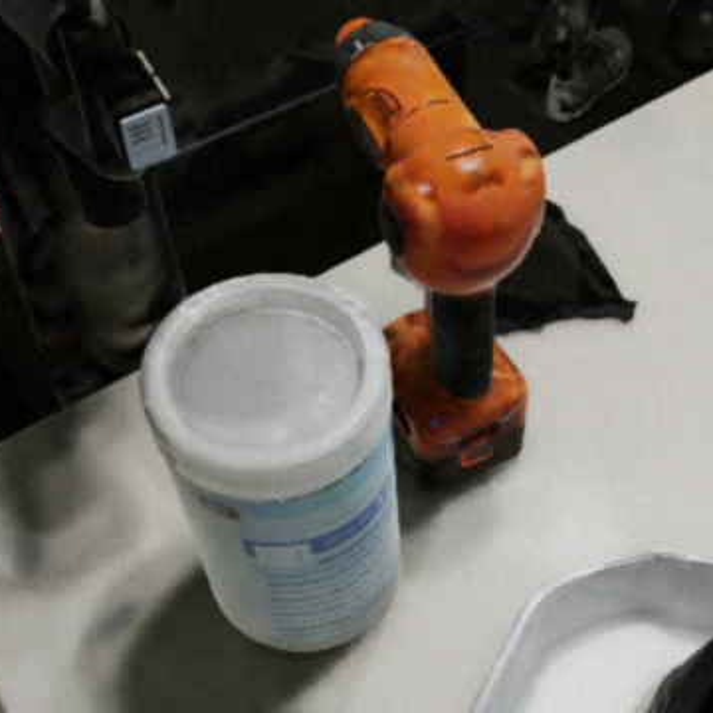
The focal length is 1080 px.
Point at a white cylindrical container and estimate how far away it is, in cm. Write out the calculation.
Position in the image: (319, 591)
Endpoints: (204, 566), (397, 524)
Size in the image = √((397 − 204)² + (566 − 524)²) = 198 px
Actual size ≈ 10.1 cm
Depth = focal length × actual size / size in the image = 1080 × 10.1 / 198 = 55.1 cm
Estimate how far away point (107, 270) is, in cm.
69.3
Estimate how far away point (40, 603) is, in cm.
62.7
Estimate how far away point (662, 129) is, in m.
0.873
